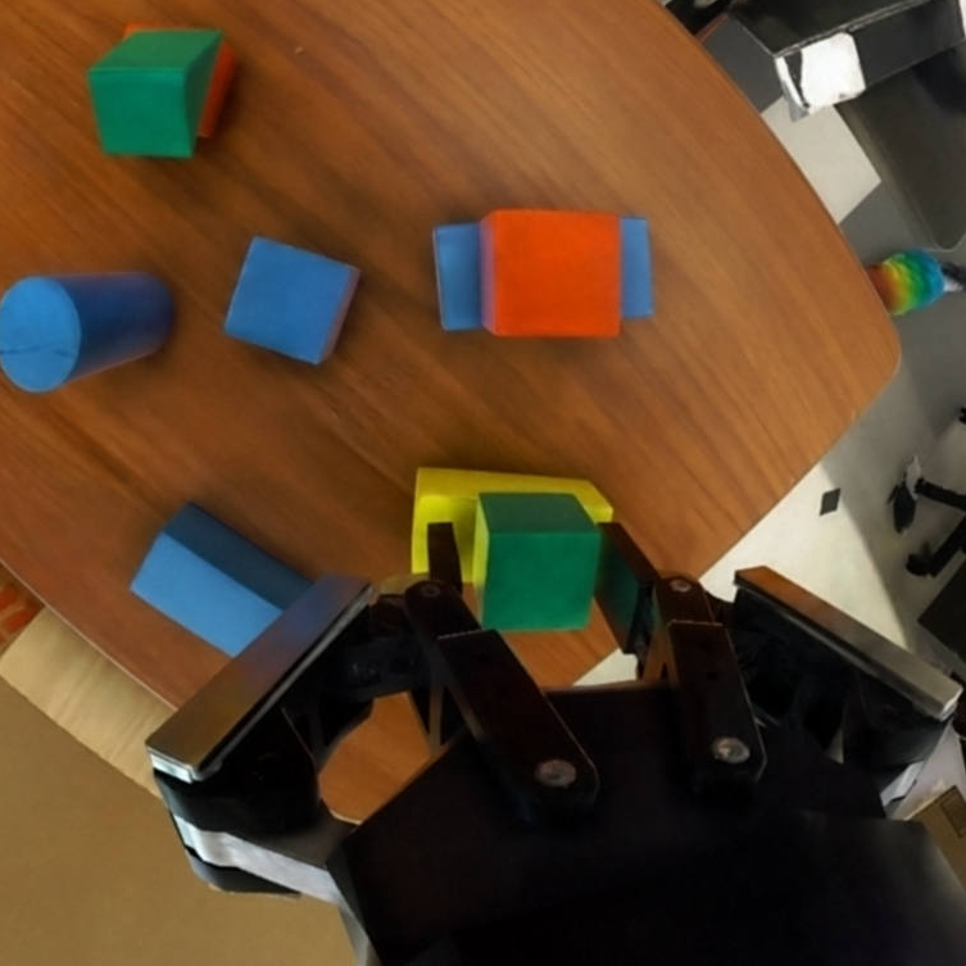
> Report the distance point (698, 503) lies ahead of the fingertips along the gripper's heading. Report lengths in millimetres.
38 mm
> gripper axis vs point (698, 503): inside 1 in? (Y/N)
N
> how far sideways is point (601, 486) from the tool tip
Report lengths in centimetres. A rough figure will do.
right: 3 cm
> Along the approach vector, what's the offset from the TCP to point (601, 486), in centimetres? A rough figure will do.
4 cm
